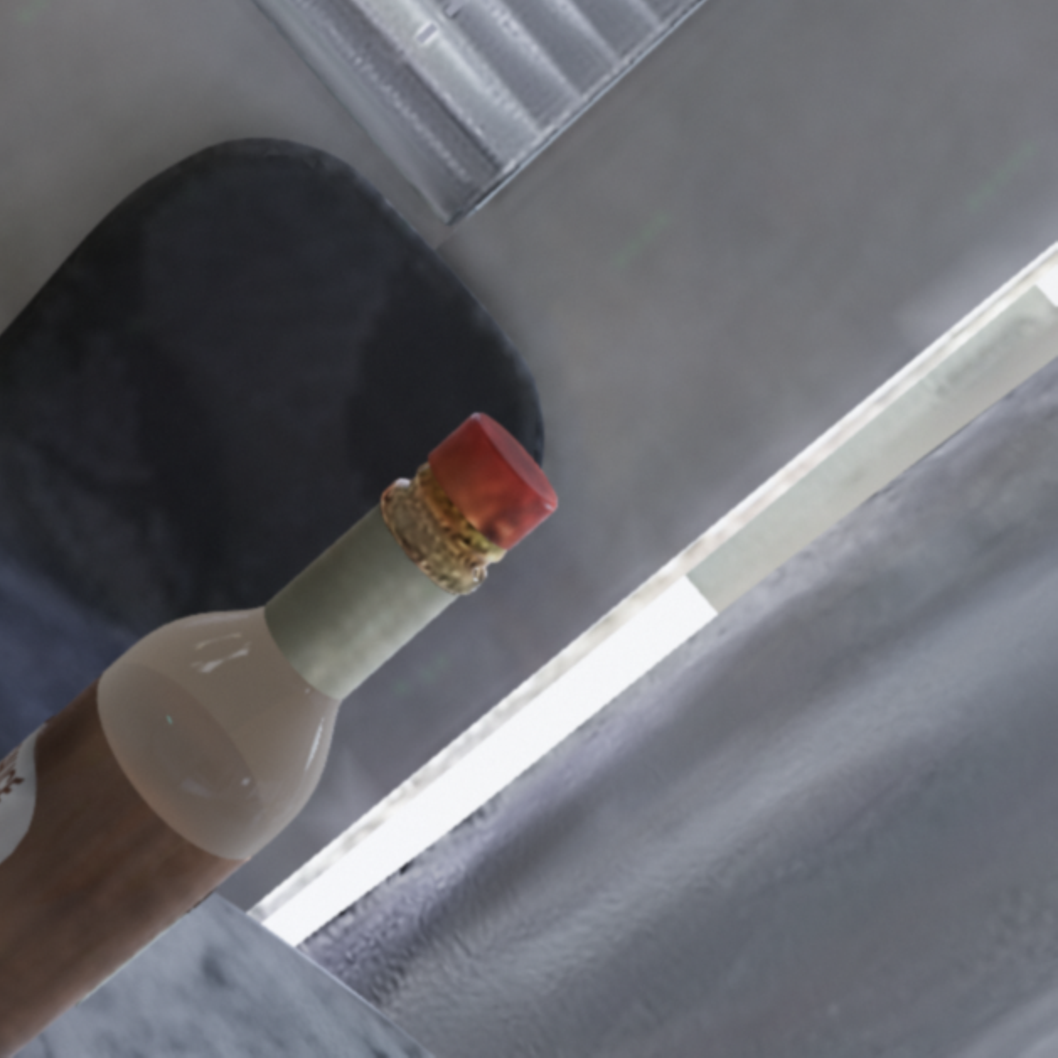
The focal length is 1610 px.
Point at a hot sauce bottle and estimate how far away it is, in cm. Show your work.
Location: (137, 831)
Edge pixels: (90, 684), (246, 860)
Size in pixels = √((246 − 90)² + (860 − 684)²) = 235 px
Real size ≈ 4.7 cm
Distance from the camera = focal length × real size / size in pixels = 1610 × 4.7 / 235 = 32.2 cm
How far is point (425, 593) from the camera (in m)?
0.310
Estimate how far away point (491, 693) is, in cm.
146.2
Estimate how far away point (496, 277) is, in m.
1.447
